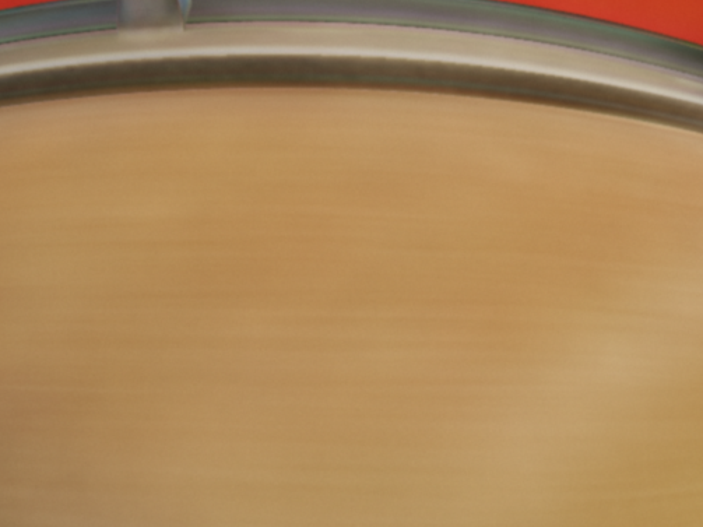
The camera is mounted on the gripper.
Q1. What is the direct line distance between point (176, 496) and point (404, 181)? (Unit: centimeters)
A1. distance from point (176, 496) to point (404, 181) is roughly 27.7 cm

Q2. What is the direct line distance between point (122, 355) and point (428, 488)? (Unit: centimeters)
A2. distance from point (122, 355) to point (428, 488) is roughly 19.2 cm

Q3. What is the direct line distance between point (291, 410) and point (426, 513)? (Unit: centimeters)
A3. distance from point (291, 410) to point (426, 513) is roughly 9.3 cm

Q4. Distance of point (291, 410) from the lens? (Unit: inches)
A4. Point (291, 410) is at a depth of 12.6 in.

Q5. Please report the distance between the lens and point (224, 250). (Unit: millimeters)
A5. Point (224, 250) lies at roughly 389 mm from the camera.

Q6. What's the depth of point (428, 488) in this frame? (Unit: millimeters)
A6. In this image, the depth of point (428, 488) is roughly 300 mm.

